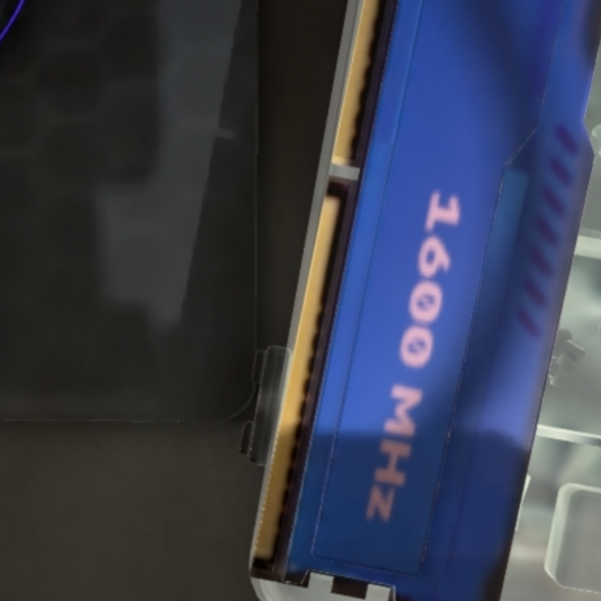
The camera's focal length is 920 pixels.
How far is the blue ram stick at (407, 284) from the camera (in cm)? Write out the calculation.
True span ≈ 3.3 cm
Edge pixels: (310, 265), (561, 315)
Span in the image = √((561 - 310)² + (315 - 265)²) = 256 px
Distance from the camera = focal length × true span / span in the image = 920 × 3.3 / 256 = 11.9 cm
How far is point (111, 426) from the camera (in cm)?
17.6
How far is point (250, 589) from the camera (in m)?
0.178
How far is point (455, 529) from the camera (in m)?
0.120
